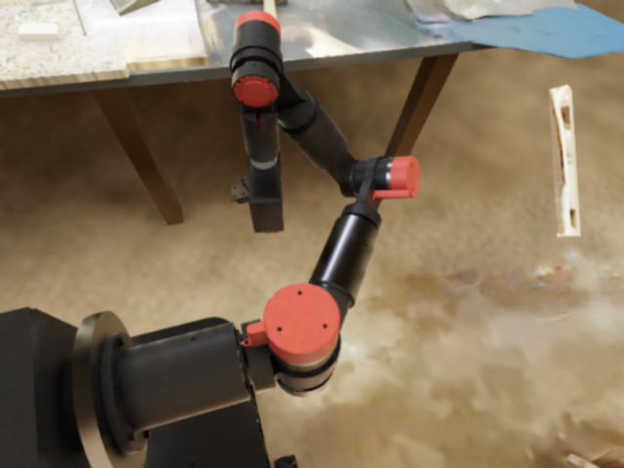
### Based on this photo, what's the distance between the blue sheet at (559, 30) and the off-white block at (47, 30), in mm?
1004 mm

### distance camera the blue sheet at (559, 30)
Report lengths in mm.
944 mm

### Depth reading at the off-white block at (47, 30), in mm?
809 mm

